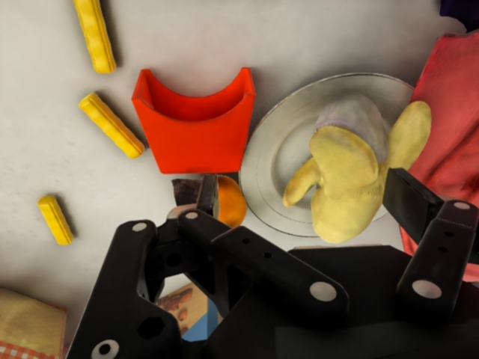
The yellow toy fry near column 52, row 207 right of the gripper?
no

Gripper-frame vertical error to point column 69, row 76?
46 mm up

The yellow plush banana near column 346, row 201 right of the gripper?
yes

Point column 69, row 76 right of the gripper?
no

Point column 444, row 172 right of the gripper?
yes

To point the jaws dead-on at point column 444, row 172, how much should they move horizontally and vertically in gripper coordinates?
120 mm right, then 21 mm down

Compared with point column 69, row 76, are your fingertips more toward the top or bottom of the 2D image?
bottom

